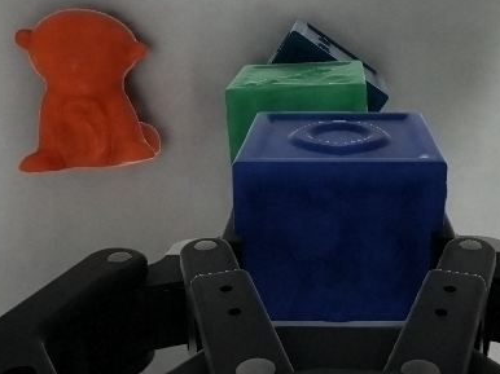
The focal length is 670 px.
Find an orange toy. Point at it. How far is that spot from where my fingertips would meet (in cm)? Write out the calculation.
Where the fingertips would meet: at (338, 221), depth: about 20.4 cm
Orange toy: at (97, 139), depth: about 32.5 cm
Forward = object depth - fingertip depth = 32.5 - 20.4 = 12.1 cm
Right of the fingertips: about -11.7 cm
Down from the fingertips: about -2.6 cm
Total distance = sqrt(forward^2 + right^2 + down^2) = sqrt(12.1^2 + (-11.7)^2 + (-2.6)^2) = 17.0 cm
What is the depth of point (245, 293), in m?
0.125
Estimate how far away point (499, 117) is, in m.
0.365
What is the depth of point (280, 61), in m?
0.301
